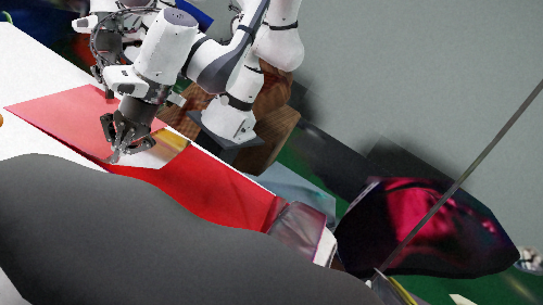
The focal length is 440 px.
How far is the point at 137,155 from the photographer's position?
3.530ft

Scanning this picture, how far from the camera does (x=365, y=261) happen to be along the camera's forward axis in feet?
6.03

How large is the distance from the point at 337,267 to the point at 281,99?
2.867 ft

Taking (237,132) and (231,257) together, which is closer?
(231,257)

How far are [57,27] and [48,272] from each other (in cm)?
236.6

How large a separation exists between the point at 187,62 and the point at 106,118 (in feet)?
0.69

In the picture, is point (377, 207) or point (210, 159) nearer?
point (210, 159)

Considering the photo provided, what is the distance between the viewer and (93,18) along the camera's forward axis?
3.775ft

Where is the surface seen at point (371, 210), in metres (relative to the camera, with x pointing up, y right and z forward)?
(-0.242, 0.423, 1.839)

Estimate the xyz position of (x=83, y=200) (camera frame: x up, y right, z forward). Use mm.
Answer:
(-62, -244, 564)

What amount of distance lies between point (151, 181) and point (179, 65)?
30.8 centimetres

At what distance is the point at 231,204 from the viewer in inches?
43.79

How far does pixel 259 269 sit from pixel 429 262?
144.1 centimetres

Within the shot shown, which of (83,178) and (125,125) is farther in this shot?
(125,125)

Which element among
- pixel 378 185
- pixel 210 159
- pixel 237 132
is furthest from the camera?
pixel 378 185

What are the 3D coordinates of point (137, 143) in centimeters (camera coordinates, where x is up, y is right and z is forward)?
(2.2, -34.4, 111.8)

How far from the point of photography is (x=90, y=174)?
1.990 ft

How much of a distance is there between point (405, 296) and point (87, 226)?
91.5cm

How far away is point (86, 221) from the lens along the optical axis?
54.6 cm

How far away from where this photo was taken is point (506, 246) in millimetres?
1887

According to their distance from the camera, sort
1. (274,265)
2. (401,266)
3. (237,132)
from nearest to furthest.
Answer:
(274,265)
(237,132)
(401,266)

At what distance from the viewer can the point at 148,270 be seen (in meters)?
0.53

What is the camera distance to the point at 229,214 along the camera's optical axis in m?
1.07
